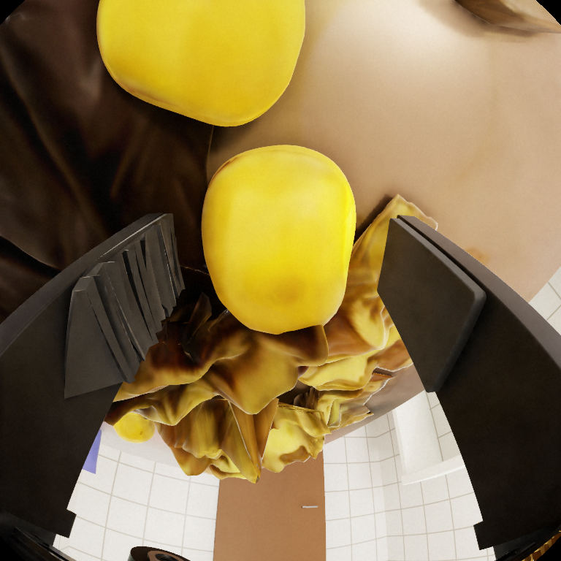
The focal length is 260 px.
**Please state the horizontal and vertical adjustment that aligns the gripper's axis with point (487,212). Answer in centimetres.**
Move 10.3 cm right and 1.4 cm up.

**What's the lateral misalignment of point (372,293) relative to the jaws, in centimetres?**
3.9 cm right or so.

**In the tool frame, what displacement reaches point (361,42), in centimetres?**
You'd move 2.8 cm right, 7.4 cm up and 1.7 cm forward.

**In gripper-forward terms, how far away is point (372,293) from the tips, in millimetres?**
Something like 16 mm.

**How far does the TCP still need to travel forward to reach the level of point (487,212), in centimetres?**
Around 2.9 cm forward.

